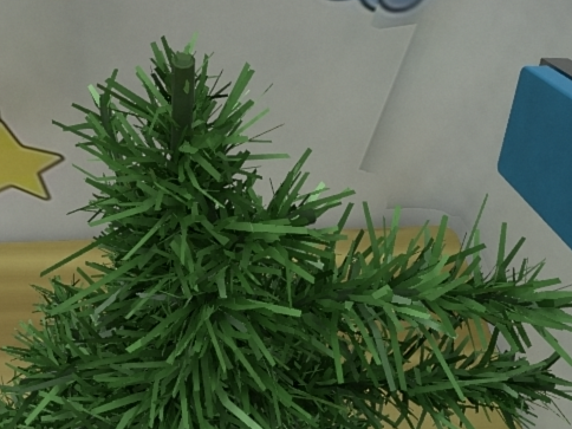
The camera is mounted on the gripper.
the spot at (x=455, y=395) vs the spot at (x=436, y=244), which is further away
spot at (x=455, y=395)
Which has the larger depth value, the spot at (x=128, y=414) or the spot at (x=36, y=320)?
spot at (x=36, y=320)
How far away does the spot at (x=44, y=375) sit from the point where this was shot? I need it in centimetres. Digits only.
16.4
is the spot at (x=208, y=186) behind the spot at (x=506, y=261) depth-wise
Nope
How far apart are the spot at (x=506, y=261) and the spot at (x=36, y=320) in real space, point to point? I need it in centimetres. Digits only.
44.3
